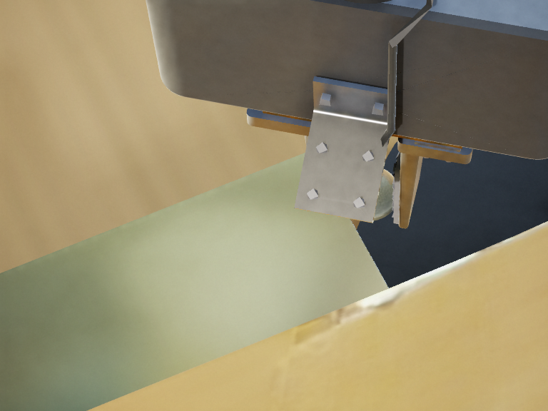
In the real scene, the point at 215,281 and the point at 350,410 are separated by 64.9cm, point to point.
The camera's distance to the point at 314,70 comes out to 69.5cm.
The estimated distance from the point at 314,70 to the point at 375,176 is 4.2cm.
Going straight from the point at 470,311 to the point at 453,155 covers 21.3cm.
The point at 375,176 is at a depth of 70.4cm.
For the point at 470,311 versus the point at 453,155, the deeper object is the point at 470,311.
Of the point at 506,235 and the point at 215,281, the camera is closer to the point at 215,281.
